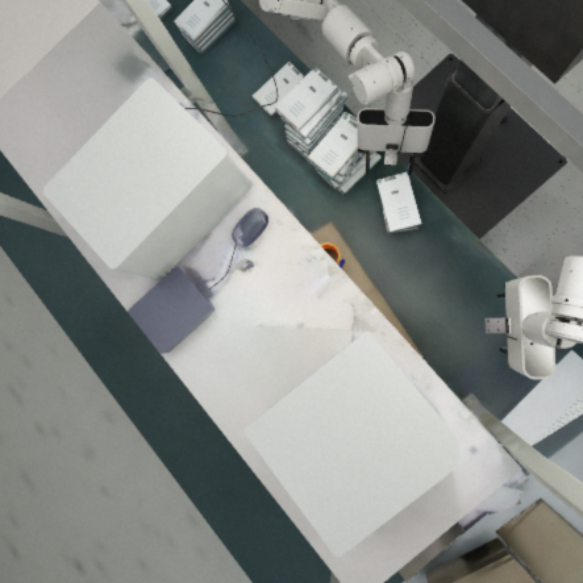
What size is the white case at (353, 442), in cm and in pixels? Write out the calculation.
Physical size ≈ 26.9 cm
Edge pixels: (288, 493), (419, 393)
Apparent size = √((419 − 288)² + (493 − 393)²) = 165 px
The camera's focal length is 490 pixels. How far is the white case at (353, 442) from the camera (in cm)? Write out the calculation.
Distance from the camera = focal length × physical size / apparent size = 490 × 26.9 / 165 = 79.9 cm
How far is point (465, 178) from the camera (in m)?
1.715
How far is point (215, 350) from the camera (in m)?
1.043
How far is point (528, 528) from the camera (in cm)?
130.1
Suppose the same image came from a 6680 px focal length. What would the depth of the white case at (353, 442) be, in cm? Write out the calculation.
Distance from the camera = focal length × physical size / apparent size = 6680 × 26.9 / 165 = 1089.0 cm
